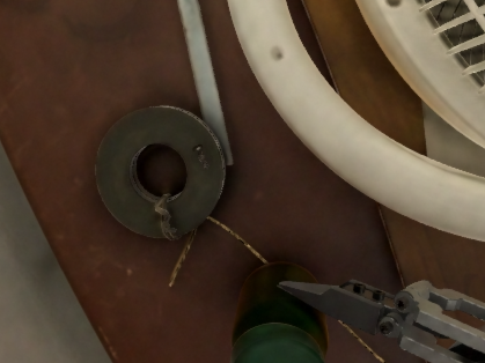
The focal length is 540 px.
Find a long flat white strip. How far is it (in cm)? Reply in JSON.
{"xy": [205, 99], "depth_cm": 27.8}
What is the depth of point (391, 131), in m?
0.273
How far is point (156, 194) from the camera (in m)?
0.295
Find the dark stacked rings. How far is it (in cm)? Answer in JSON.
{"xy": [164, 121], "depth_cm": 26.6}
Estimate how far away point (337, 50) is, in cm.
26.1
